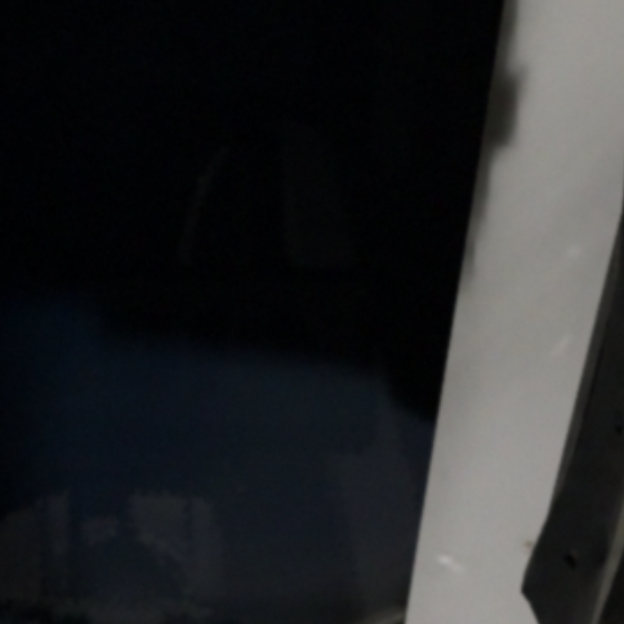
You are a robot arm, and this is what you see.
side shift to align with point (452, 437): Right by 0.04 meters.
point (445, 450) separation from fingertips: 0.07 meters.
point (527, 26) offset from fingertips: Right by 0.04 meters, up by 0.02 meters and forward by 0.02 meters.
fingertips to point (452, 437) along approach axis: 0.02 meters.
